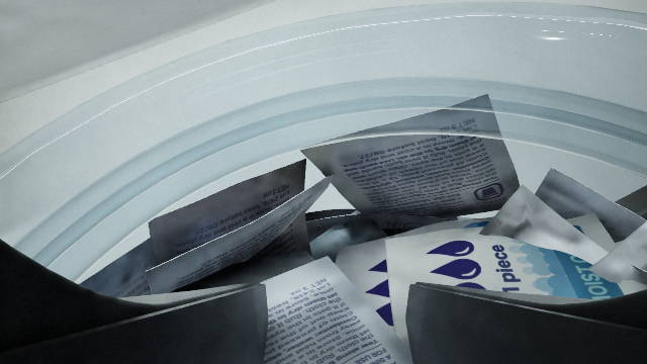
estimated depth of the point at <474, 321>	66 millimetres
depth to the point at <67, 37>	443 millimetres
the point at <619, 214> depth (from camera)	132 millimetres
